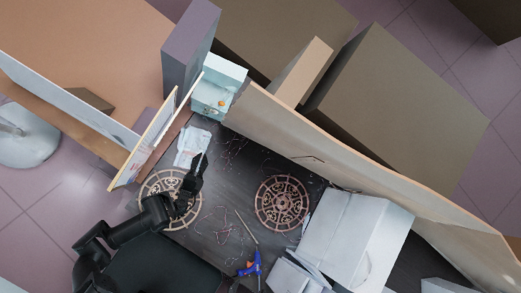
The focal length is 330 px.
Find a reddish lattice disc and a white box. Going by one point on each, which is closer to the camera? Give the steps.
Reddish lattice disc: pixel (280, 198), depth ≈ 152.8 cm
White box: pixel (376, 238), depth ≈ 113.8 cm
Comparison: 113.8 < 152.8
Answer: white box
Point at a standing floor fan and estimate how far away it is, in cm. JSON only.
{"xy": [23, 142], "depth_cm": 191.1}
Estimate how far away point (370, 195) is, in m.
1.300
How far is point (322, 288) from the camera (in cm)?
118.7
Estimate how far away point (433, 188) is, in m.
1.776
